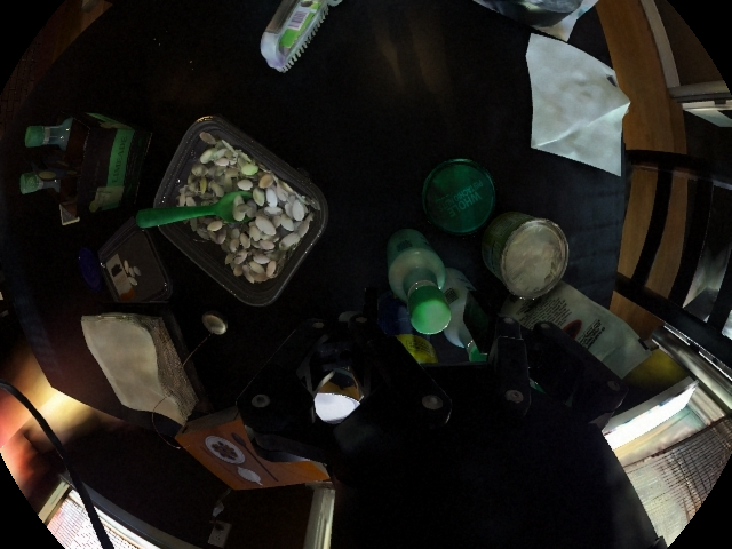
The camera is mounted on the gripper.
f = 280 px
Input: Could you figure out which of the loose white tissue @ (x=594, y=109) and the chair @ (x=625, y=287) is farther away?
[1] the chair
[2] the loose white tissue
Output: 1
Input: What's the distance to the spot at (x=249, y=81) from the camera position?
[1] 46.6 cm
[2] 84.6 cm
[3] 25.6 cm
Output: 3
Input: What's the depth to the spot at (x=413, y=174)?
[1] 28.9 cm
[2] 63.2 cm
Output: 1
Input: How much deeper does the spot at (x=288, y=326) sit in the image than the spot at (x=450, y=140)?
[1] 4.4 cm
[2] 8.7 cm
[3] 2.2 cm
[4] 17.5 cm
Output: 2
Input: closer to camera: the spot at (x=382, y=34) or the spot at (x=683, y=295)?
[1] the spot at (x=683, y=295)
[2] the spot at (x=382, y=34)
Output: 2
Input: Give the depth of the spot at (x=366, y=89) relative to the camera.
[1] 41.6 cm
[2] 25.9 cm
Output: 2
